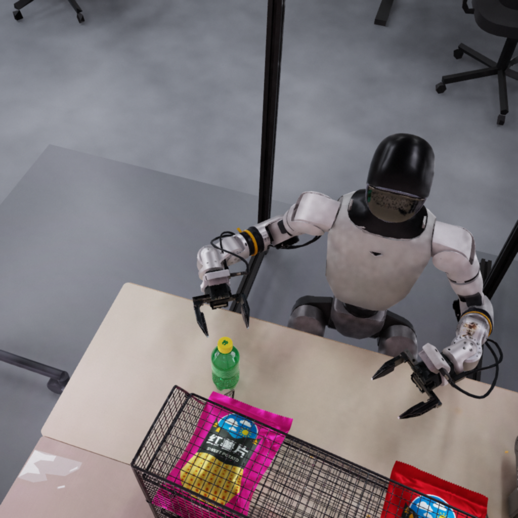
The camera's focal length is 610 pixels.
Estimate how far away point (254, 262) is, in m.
2.38
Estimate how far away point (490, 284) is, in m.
2.19
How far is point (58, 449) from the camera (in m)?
1.22
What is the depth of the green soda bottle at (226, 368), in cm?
124.2
